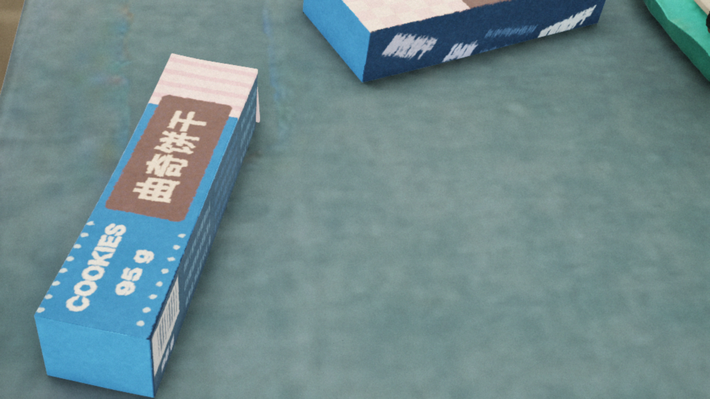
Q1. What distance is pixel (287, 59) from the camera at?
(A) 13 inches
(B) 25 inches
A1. B

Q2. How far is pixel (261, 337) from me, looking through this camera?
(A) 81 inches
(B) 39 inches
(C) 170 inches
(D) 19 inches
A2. D

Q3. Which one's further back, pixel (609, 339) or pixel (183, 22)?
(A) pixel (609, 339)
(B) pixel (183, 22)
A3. B

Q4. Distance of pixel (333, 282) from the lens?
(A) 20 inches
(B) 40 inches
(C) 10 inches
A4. A

